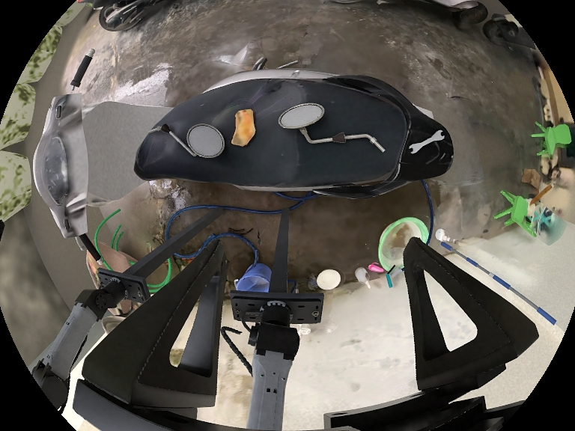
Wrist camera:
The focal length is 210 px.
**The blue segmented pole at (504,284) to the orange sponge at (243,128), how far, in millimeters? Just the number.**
1665

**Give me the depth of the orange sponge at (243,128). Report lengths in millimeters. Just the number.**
521

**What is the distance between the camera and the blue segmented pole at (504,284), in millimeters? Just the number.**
744

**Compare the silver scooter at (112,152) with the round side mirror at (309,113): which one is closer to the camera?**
round side mirror

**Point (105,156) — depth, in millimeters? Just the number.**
565

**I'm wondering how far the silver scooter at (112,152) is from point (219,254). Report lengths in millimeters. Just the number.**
908

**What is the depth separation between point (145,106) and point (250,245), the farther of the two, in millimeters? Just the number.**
739

